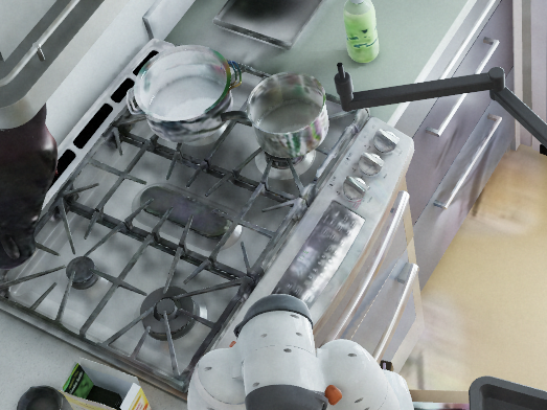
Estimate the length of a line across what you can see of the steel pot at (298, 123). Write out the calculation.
Actual size ≈ 18.3 cm
Edge pixels: (256, 140), (323, 88)
Size in the image = √((323 - 256)² + (140 - 88)²) = 85 px
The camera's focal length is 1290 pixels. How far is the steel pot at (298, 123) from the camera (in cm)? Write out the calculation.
Depth = focal length × actual size / size in the image = 1290 × 18.3 / 85 = 277.7 cm
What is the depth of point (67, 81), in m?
2.899
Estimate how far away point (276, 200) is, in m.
2.776
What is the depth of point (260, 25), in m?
3.093
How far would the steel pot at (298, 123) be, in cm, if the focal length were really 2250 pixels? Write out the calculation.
Depth = focal length × actual size / size in the image = 2250 × 18.3 / 85 = 484.4 cm
